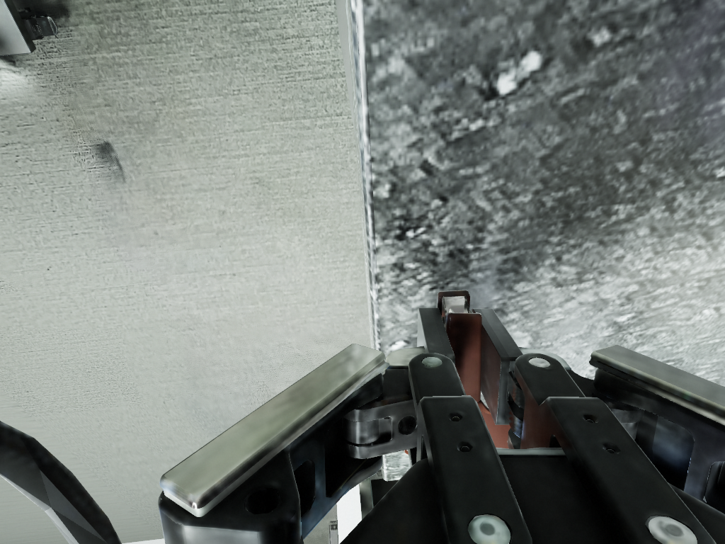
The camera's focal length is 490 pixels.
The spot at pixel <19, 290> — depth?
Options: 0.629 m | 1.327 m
1.327 m
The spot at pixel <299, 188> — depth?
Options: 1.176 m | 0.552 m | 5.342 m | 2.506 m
1.176 m
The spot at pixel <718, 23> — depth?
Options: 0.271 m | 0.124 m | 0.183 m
0.124 m
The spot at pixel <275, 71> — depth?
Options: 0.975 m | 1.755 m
0.975 m
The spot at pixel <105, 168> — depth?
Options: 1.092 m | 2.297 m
1.092 m
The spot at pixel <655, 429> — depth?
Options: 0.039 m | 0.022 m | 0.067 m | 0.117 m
0.117 m
